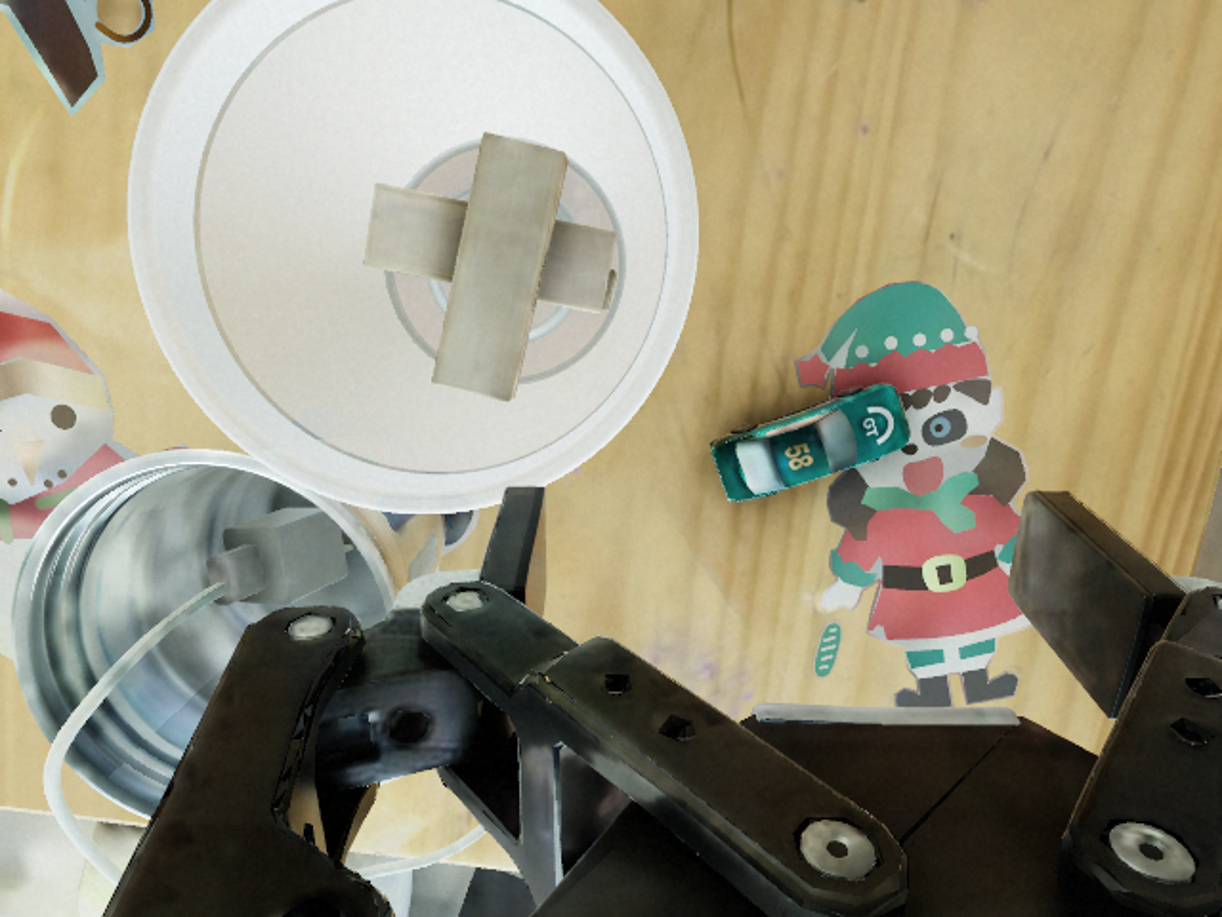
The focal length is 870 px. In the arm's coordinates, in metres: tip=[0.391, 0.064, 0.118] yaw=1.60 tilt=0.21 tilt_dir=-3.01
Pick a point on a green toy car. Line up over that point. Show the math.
Green toy car: at (879, 421)
Spot straight below the gripper: (704, 410)
Offset right in the picture ~ 0.061 m
Offset up in the picture ~ -0.002 m
Picture right, in the arm's axes = (cos(yaw), sin(yaw)) = (cos(1.60), sin(1.60)) = (-0.029, 1.000)
Picture up, in the arm's axes = (-sin(yaw), cos(yaw)) = (-1.000, -0.029)
Move = offset right * picture right + offset up * picture up = 0.061 * (-0.029, 1.000) + (-0.002) * (-1.000, -0.029) = (0.000, 0.061) m
Goal = tip + move = (0.391, 0.064) + (0.000, 0.061) = (0.391, 0.125) m
Distance to move = sqrt(0.000**2 + 0.061**2) = 0.061 m
Already lined up (within 0.02 m)? 0.061 >= 0.02, so no
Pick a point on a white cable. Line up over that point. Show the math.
White cable: at (54, 782)
Spot straight below the gripper: (704, 410)
Offset right in the picture ~ -0.167 m
Offset up in the picture ~ -0.079 m
Picture right, in the arm's axes = (cos(yaw), sin(yaw)) = (cos(1.60), sin(1.60)) = (-0.029, 1.000)
Picture up, in the arm's axes = (-sin(yaw), cos(yaw)) = (-1.000, -0.029)
Move = offset right * picture right + offset up * picture up = -0.167 * (-0.029, 1.000) + (-0.079) * (-1.000, -0.029) = (0.084, -0.165) m
Goal = tip + move = (0.391, 0.064) + (0.084, -0.165) = (0.475, -0.101) m
Distance to move = sqrt(0.084**2 + (-0.165)**2) = 0.185 m
Already lined up (within 0.02 m)? 0.185 >= 0.02, so no
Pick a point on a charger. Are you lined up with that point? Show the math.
Charger: at (275, 549)
Spot straight below the gripper: (704, 410)
Offset right in the picture ~ -0.141 m
Offset up in the picture ~ -0.041 m
Picture right, in the arm's axes = (cos(yaw), sin(yaw)) = (cos(1.60), sin(1.60)) = (-0.029, 1.000)
Picture up, in the arm's axes = (-sin(yaw), cos(yaw)) = (-1.000, -0.029)
Move = offset right * picture right + offset up * picture up = -0.141 * (-0.029, 1.000) + (-0.041) * (-1.000, -0.029) = (0.045, -0.140) m
Goal = tip + move = (0.391, 0.064) + (0.045, -0.140) = (0.436, -0.076) m
Distance to move = sqrt(0.045**2 + (-0.140)**2) = 0.147 m
Lined up (within 0.02 m)? 0.147 >= 0.02, so no
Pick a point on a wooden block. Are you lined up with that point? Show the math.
Wooden block: at (476, 310)
Spot straight below the gripper: (704, 410)
Offset right in the picture ~ -0.073 m
Offset up in the picture ~ 0.035 m
Picture right, in the arm's axes = (cos(yaw), sin(yaw)) = (cos(1.60), sin(1.60)) = (-0.029, 1.000)
Picture up, in the arm's axes = (-sin(yaw), cos(yaw)) = (-1.000, -0.029)
Move = offset right * picture right + offset up * picture up = -0.073 * (-0.029, 1.000) + 0.035 * (-1.000, -0.029) = (-0.033, -0.074) m
Goal = tip + move = (0.391, 0.064) + (-0.033, -0.074) = (0.358, -0.010) m
Distance to move = sqrt((-0.033)**2 + (-0.074)**2) = 0.081 m
Lined up (within 0.02 m)? 0.081 >= 0.02, so no
